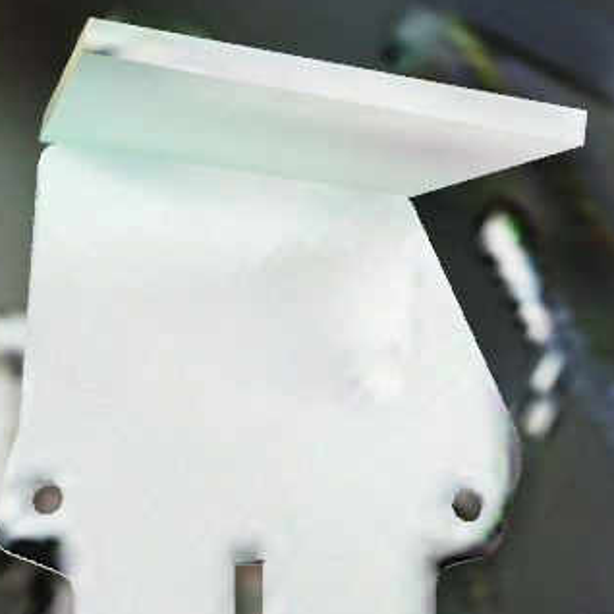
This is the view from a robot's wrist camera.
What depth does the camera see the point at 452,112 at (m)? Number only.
0.19
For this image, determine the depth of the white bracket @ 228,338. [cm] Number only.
21
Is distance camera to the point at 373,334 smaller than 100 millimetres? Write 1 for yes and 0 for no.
0
